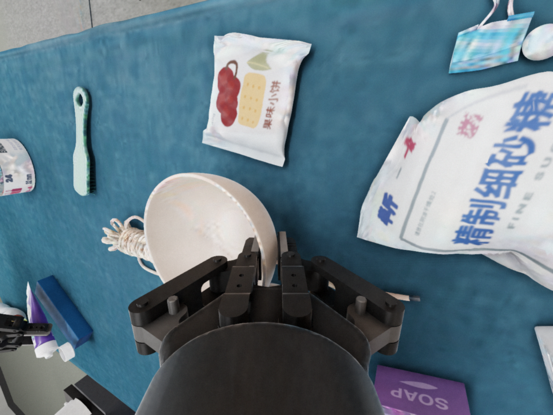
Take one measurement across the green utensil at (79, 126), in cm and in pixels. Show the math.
Physical size ≈ 15.5 cm
Edge pixels: (77, 86), (85, 195)
Size in pixels = sqrt((85 - 77)^2 + (195 - 86)^2) = 109 px
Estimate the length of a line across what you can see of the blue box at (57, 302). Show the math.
Physical size ≈ 16.6 cm
Edge pixels: (41, 279), (85, 342)
Size in pixels = sqrt((85 - 41)^2 + (342 - 279)^2) = 77 px
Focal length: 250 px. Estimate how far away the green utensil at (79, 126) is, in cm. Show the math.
Depth = focal length * physical size / size in pixels = 250 * 15.5 / 109 = 35.6 cm
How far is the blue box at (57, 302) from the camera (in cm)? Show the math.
Depth = focal length * physical size / size in pixels = 250 * 16.6 / 77 = 53.9 cm
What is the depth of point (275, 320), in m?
0.110
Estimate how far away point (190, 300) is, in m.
0.135
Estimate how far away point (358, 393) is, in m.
0.062
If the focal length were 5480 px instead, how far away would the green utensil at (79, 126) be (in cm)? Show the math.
Depth = focal length * physical size / size in pixels = 5480 * 15.5 / 109 = 779.3 cm
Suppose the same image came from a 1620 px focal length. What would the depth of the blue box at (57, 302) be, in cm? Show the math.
Depth = focal length * physical size / size in pixels = 1620 * 16.6 / 77 = 349.2 cm
